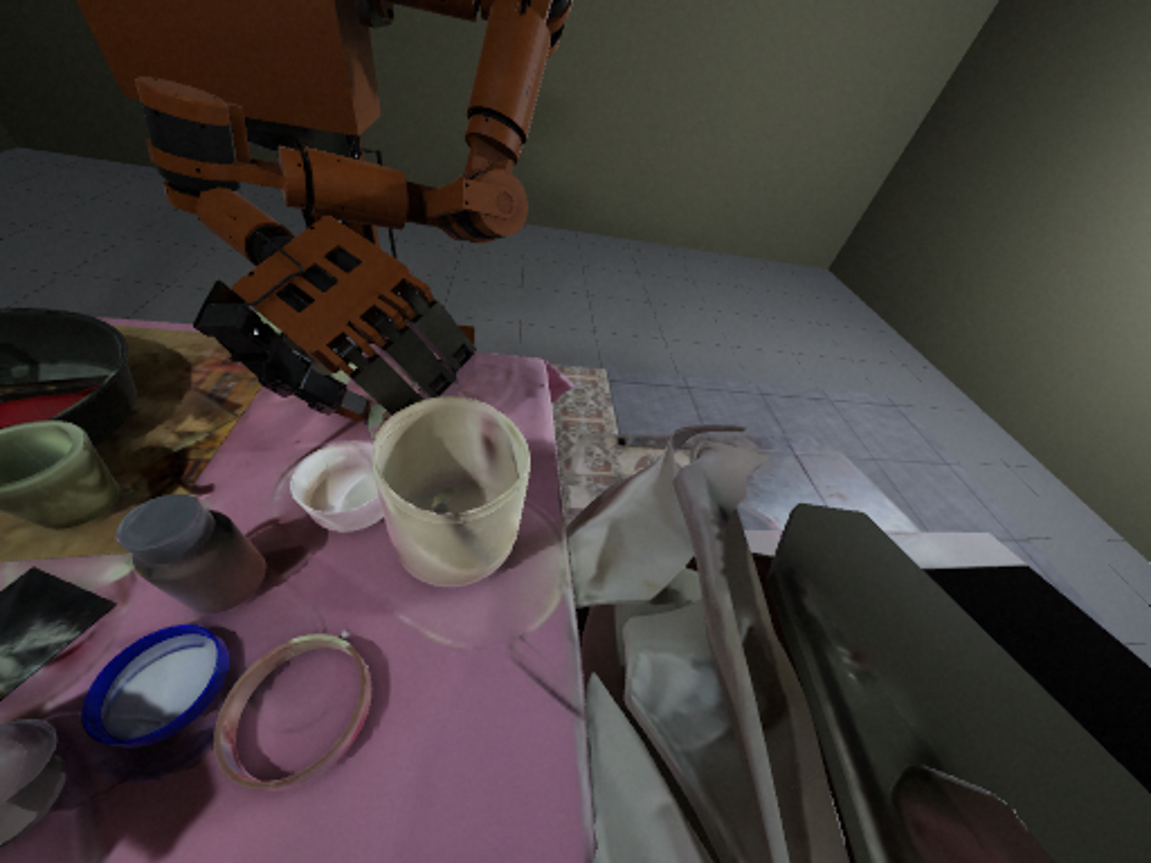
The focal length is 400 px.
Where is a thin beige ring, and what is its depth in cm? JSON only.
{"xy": [225, 762], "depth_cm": 25.3}
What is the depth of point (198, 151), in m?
0.400
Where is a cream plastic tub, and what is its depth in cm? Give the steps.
Location: (419, 432)
Edges: (451, 395), (451, 586)
Size in the image = 586 - 395 = 191 px
True size: about 16.9 cm
Depth = focal length * true size / size in the image = 400 * 16.9 / 191 = 35.4 cm
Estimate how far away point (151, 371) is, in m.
0.483
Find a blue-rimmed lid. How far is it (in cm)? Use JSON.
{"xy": [142, 695], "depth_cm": 28.2}
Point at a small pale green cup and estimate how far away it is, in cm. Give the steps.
Location: (34, 455)
Edges: (59, 420), (59, 528)
Size in the image = 528 - 420 = 108 px
True size: about 9.1 cm
Depth = focal length * true size / size in the image = 400 * 9.1 / 108 = 33.7 cm
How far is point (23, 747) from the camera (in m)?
0.226
